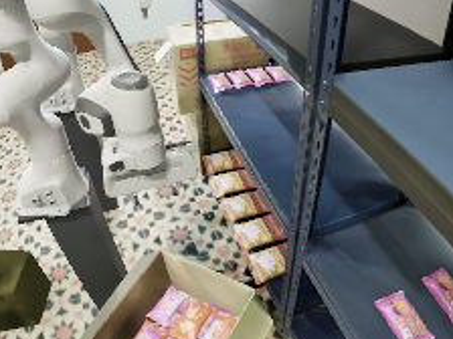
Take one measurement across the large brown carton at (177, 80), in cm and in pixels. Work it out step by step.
True span ≈ 38.2 cm
Edges: (174, 26), (179, 114)
Span in pixels = √((179 − 174)² + (114 − 26)²) = 88 px
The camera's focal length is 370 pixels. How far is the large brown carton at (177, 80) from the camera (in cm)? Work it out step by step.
Distance from the camera = focal length × true span / span in pixels = 370 × 38.2 / 88 = 160.6 cm
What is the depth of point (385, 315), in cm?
66.2
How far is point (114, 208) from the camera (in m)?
1.596
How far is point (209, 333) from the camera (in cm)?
96.6
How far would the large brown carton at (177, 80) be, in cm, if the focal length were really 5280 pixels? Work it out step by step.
Distance from the camera = focal length × true span / span in pixels = 5280 × 38.2 / 88 = 2292.0 cm
